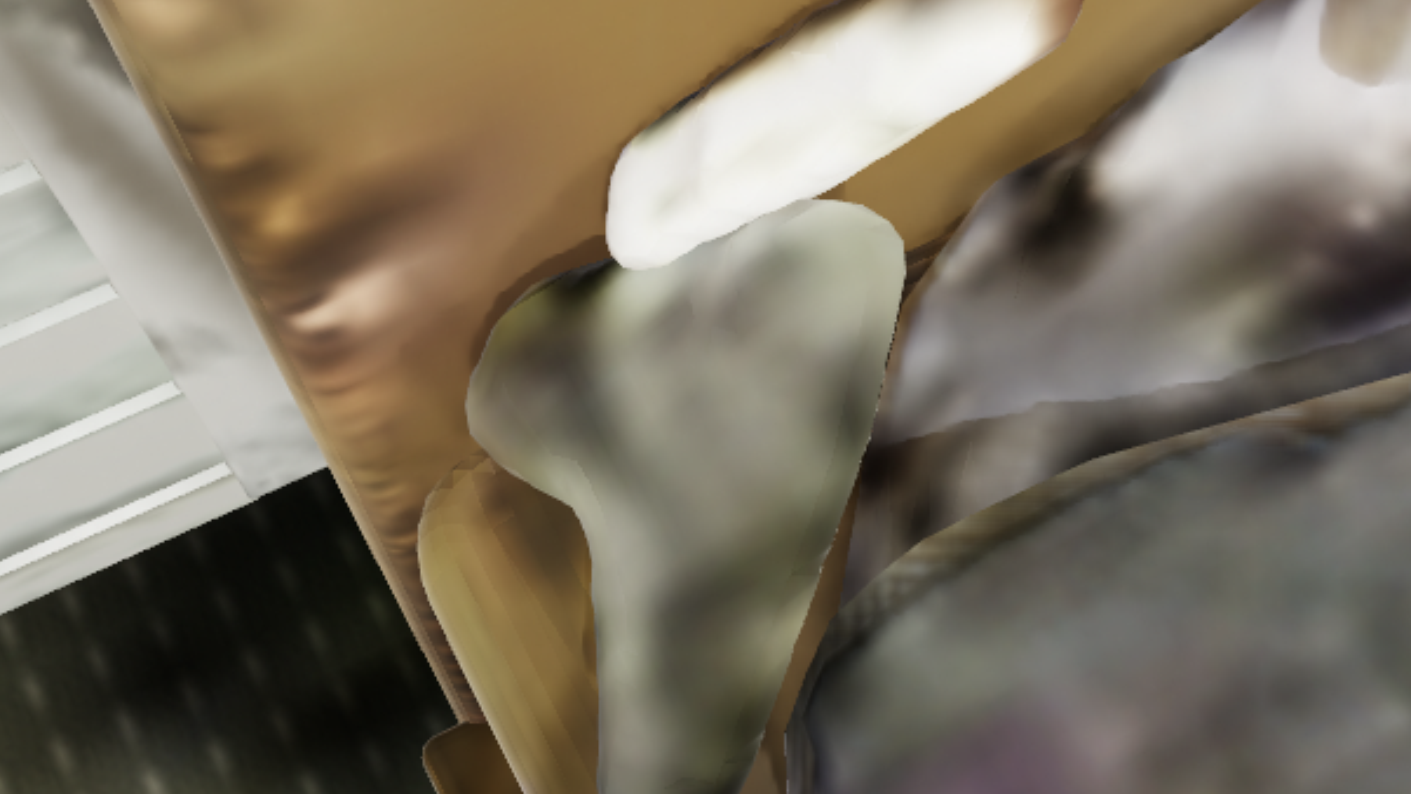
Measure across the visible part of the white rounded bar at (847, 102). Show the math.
Actual span ≈ 2.3 cm
Endpoints: (798, 22), (881, 157)
Span in pixels = √((881 - 798)² + (157 - 22)²) = 158 px
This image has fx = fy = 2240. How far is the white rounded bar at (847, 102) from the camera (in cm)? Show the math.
Distance = focal length · actual span / span in pixels = 2240 · 2.3 / 158 = 32.6 cm
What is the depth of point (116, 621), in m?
0.859
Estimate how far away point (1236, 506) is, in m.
0.347
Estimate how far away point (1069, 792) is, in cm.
34.0
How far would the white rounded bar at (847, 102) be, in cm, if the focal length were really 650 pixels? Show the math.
Distance = focal length · actual span / span in pixels = 650 · 2.3 / 158 = 9.5 cm
